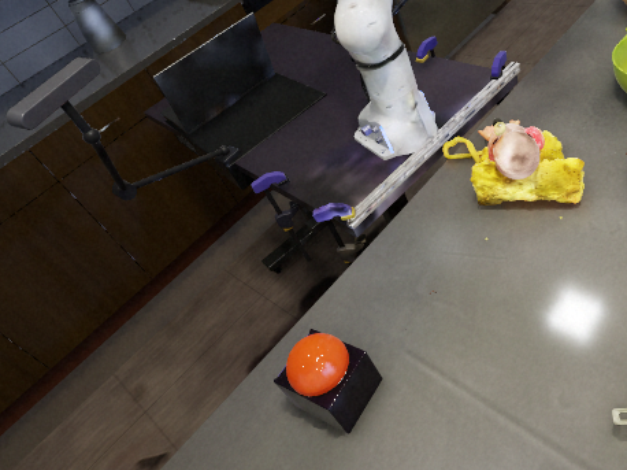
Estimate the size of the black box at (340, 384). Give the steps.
Physical size: about 13.5 cm
Edge pixels: (288, 355), (369, 401)
Apparent size = sqrt((369 - 288)^2 + (401 - 355)^2) = 93 px
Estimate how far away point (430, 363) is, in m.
0.800
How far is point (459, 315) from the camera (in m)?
0.843
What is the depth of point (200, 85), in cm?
160.7
